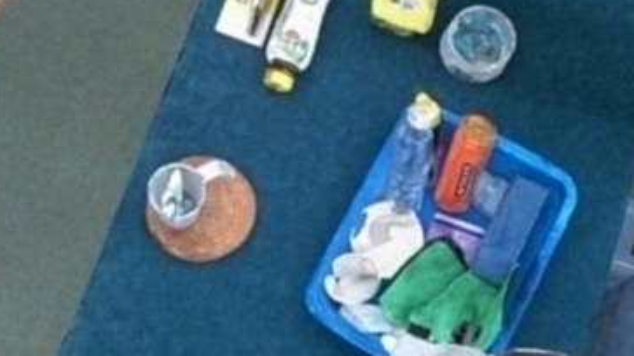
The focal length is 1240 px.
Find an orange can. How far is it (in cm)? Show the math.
Location: (467, 164)
Opposite edges: (445, 209), (483, 117)
Size in pixels = sqrt((483 - 445)**2 + (209 - 117)**2) = 100 px
Actual size ~ 14.6 cm
Depth = focal length * actual size / size in pixels = 1240 * 14.6 / 100 = 181.0 cm
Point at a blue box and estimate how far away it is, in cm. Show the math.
Location: (519, 208)
Opposite edges: (485, 277), (531, 181)
Size in pixels = sqrt((531 - 485)**2 + (277 - 181)**2) = 106 px
Actual size ~ 15.7 cm
Depth = focal length * actual size / size in pixels = 1240 * 15.7 / 106 = 183.7 cm
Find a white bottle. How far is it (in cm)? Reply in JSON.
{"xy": [294, 21], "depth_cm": 184.3}
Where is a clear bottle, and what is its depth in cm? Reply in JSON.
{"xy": [407, 180], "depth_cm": 176.1}
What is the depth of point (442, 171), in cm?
180.0
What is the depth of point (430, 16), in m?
1.86
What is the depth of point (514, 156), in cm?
178.8
